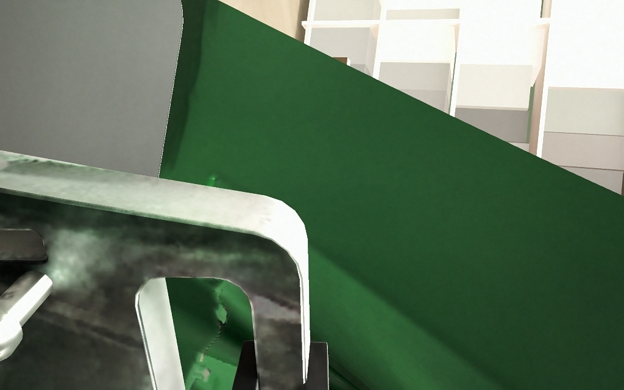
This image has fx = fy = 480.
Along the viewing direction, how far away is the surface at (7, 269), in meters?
Approximately 0.12 m.
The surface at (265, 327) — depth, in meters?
Depth: 0.13 m.
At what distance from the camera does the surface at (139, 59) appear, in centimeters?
Roughly 49 cm.
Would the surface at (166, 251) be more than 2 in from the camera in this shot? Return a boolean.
True
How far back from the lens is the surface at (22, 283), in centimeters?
Around 12 cm.
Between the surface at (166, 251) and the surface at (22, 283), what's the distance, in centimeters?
Somewhere around 4 cm.
